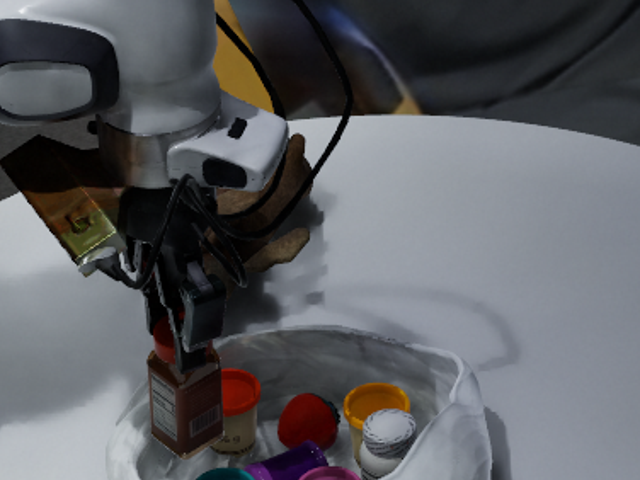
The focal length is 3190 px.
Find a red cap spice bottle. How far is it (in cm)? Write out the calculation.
Position in the image: (186, 421)
Opposite edges: (149, 406), (222, 402)
Apparent span = √((222 - 149)² + (406 - 402)²) = 73 px
True span ≈ 5.5 cm
Distance = focal length × true span / apparent span = 3190 × 5.5 / 73 = 240.3 cm
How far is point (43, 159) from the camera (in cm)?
224.8
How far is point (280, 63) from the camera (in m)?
3.467
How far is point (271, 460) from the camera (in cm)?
241.8
